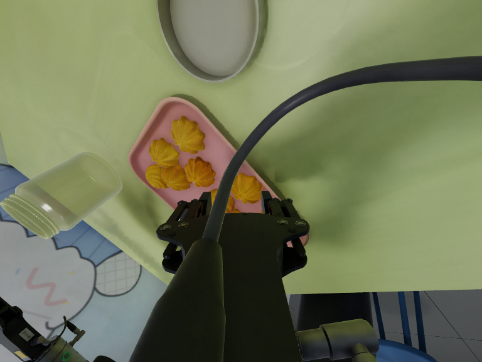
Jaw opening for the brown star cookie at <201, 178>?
The brown star cookie at <201, 178> is roughly 0.037 m across.
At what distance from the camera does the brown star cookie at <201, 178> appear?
The camera sees the brown star cookie at <201, 178> at a depth of 0.239 m.
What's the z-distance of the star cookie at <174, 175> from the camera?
The picture puts the star cookie at <174, 175> at a depth of 0.257 m.
